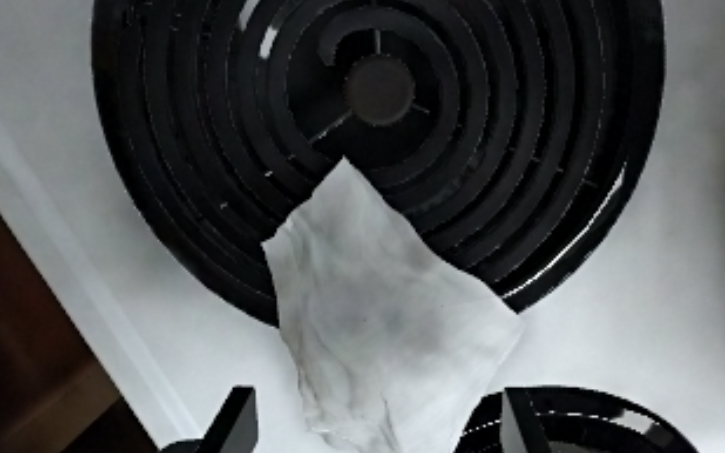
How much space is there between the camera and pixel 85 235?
257 mm

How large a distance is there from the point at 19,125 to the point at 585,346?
0.930 feet

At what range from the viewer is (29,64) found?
24.1 cm

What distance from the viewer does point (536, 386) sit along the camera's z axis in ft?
0.829

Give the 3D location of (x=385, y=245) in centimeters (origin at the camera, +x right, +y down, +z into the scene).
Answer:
(1.0, 0.8, 20.7)

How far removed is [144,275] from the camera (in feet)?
0.851

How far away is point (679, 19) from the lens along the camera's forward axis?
0.208m

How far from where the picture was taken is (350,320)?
0.195 m

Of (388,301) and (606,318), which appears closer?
(388,301)

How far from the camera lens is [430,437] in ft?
0.736

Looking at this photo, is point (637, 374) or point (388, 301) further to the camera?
point (637, 374)

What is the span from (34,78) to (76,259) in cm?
8.3

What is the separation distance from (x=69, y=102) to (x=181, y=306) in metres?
0.105

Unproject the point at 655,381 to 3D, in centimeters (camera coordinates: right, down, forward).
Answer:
(14.6, 7.7, 24.6)

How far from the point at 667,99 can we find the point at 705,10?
0.038m

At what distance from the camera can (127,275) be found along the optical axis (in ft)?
0.854
